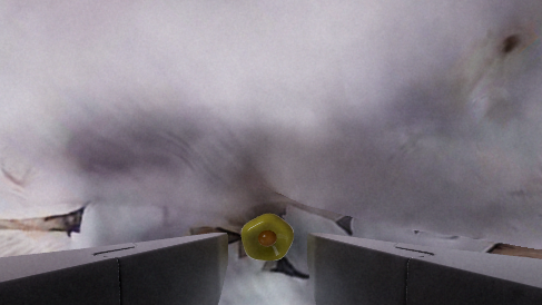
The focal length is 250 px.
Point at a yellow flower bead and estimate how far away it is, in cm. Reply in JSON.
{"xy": [271, 228], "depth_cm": 8.8}
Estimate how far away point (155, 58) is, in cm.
7.6
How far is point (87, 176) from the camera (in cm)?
8.7
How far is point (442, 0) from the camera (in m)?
0.07
